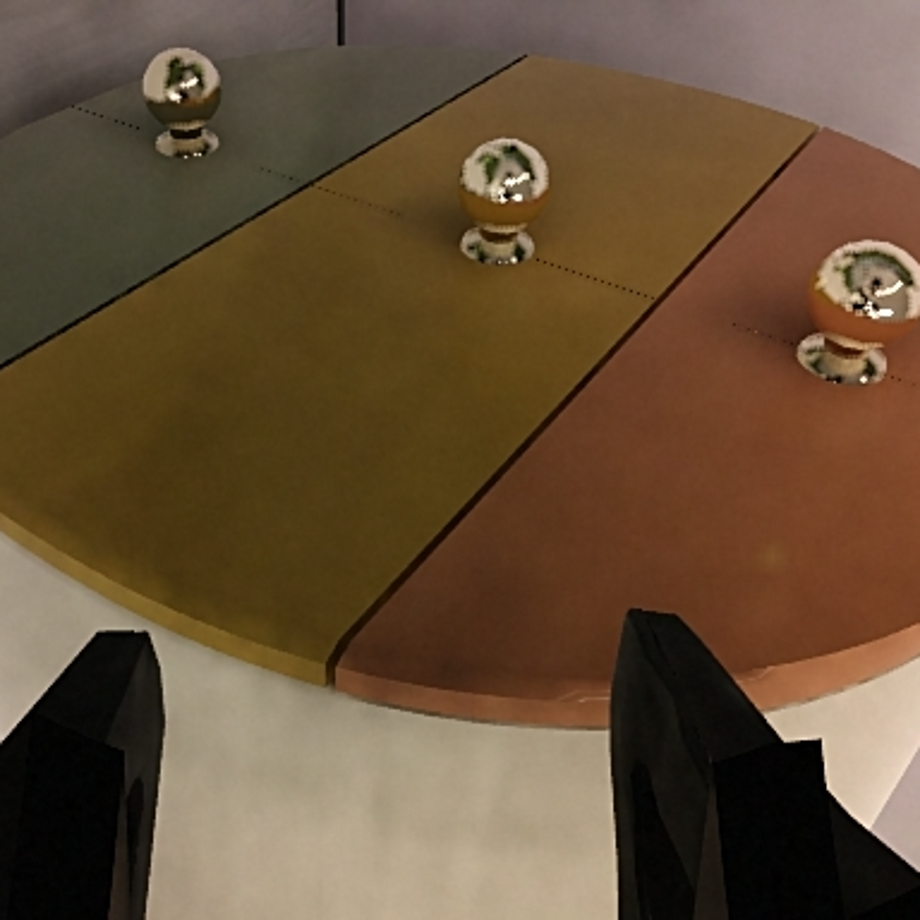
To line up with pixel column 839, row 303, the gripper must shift right.
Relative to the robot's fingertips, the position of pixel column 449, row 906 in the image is lower.
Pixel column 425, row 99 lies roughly 218 millimetres from the fingertips.
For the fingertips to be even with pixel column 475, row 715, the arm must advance 18 millimetres.
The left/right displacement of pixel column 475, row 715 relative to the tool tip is 16 millimetres right.
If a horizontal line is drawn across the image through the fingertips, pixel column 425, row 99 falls above it.
